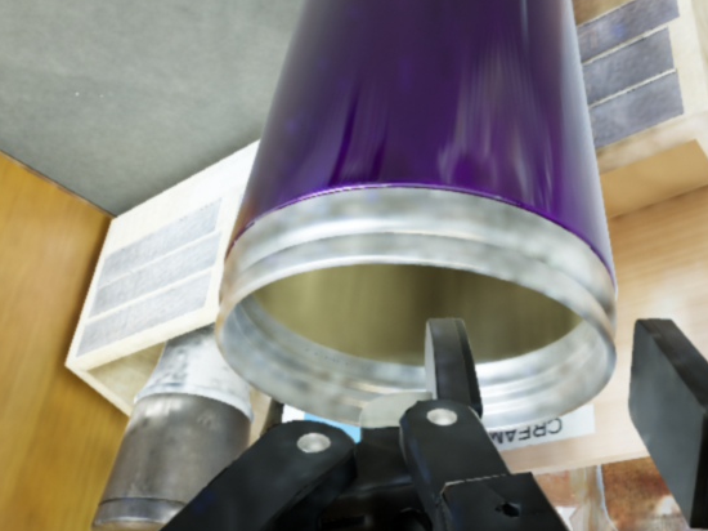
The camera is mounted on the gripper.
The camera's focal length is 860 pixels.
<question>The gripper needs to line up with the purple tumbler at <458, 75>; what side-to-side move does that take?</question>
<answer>1.7 cm left</answer>
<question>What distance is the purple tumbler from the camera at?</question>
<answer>16.9 cm</answer>
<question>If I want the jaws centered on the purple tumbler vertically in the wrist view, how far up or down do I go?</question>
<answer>5.6 cm up</answer>
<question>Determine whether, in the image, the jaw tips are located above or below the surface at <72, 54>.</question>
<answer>below</answer>
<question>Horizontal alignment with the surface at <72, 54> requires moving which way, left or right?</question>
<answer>left</answer>
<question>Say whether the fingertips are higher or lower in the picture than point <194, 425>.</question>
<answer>higher</answer>
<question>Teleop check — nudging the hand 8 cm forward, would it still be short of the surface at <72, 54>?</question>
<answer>yes</answer>
